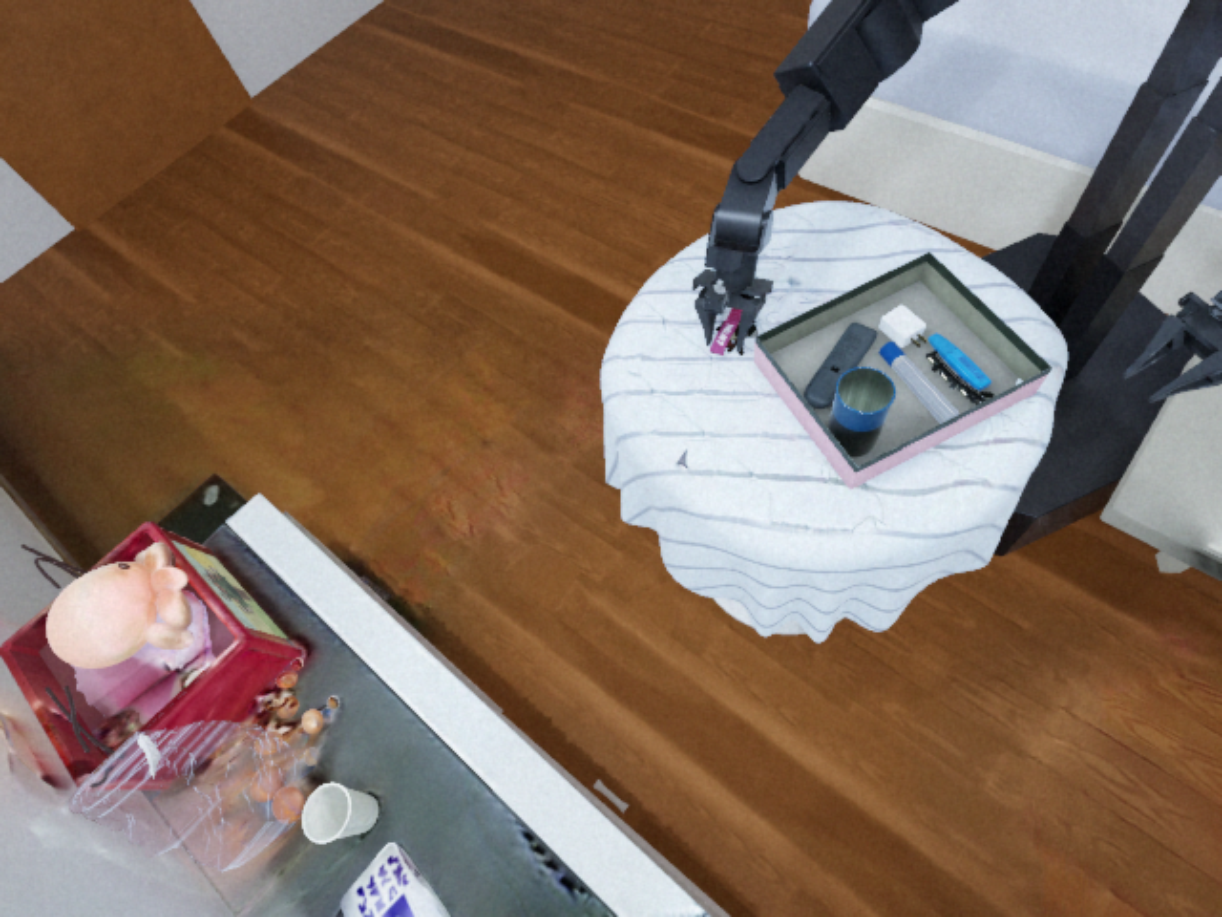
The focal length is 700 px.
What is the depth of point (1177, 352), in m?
1.500
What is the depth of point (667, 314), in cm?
108.9
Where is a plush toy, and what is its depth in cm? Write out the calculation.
Pixel: (107, 602)
Edges: (108, 565), (129, 656)
Apparent size = sqrt((129 - 108)**2 + (656 - 565)**2) = 93 px
Actual size ~ 14.3 cm
Depth = focal length * actual size / apparent size = 700 * 14.3 / 93 = 107.6 cm
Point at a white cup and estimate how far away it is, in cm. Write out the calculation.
Pixel: (350, 814)
Edges: (301, 819), (376, 799)
Apparent size = sqrt((376 - 301)**2 + (819 - 799)**2) = 78 px
Actual size ~ 11.1 cm
Depth = focal length * actual size / apparent size = 700 * 11.1 / 78 = 99.6 cm
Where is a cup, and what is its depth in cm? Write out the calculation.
Pixel: (862, 432)
Edges: (834, 401), (885, 422)
Apparent size = sqrt((885 - 834)**2 + (422 - 401)**2) = 55 px
Actual size ~ 6.8 cm
Depth = focal length * actual size / apparent size = 700 * 6.8 / 55 = 86.5 cm
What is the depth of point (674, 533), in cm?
105.8
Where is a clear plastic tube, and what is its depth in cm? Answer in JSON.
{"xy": [905, 367], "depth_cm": 95.4}
